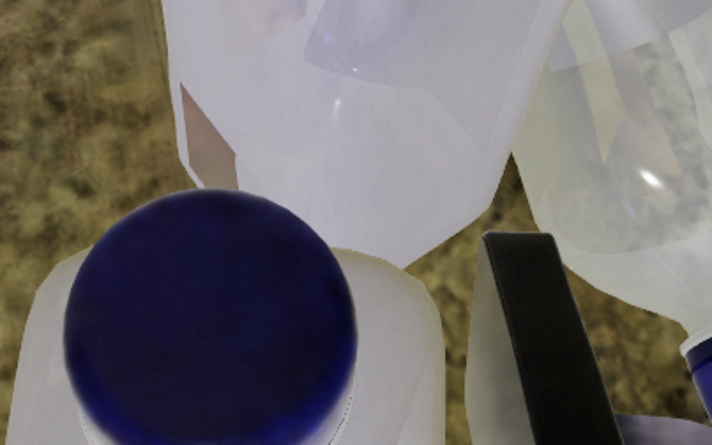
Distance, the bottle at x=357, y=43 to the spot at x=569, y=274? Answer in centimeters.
14.5 cm
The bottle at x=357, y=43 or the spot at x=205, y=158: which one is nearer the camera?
the bottle at x=357, y=43
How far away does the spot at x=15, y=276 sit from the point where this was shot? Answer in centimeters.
32.1 cm
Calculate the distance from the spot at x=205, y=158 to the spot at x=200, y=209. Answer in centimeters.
15.9 cm
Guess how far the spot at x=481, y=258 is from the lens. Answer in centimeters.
13.2 cm
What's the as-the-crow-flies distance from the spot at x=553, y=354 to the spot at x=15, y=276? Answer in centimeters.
22.9 cm
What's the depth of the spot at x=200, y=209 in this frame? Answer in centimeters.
13.7 cm
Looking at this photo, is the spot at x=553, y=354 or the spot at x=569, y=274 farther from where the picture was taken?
the spot at x=569, y=274
